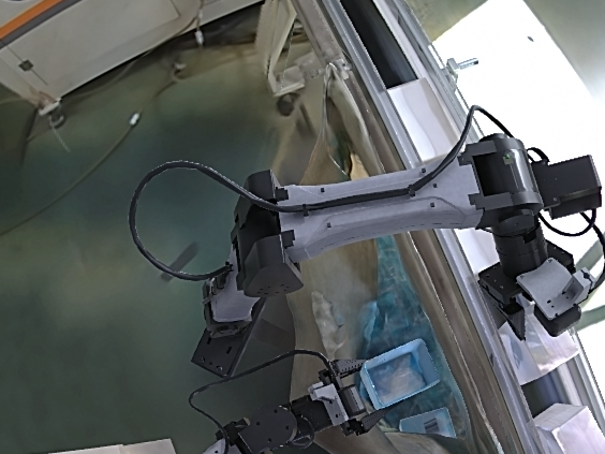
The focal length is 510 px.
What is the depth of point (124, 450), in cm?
126.1
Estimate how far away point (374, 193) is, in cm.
43.6
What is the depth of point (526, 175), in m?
0.437
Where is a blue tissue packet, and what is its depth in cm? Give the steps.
Pixel: (386, 384)
Endpoints: (389, 351), (409, 397)
Size in the image = √((409 − 389)² + (397 − 351)²) = 50 px
Actual size ≈ 7.2 cm
Distance = focal length × actual size / size in the image = 510 × 7.2 / 50 = 73.4 cm
